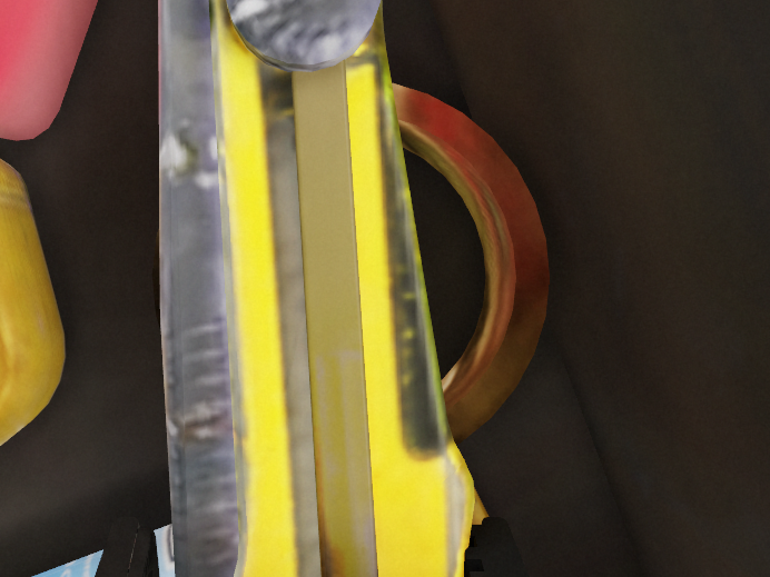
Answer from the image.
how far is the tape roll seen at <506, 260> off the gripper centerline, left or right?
right 4.4 centimeters
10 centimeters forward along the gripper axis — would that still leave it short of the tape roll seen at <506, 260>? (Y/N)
N
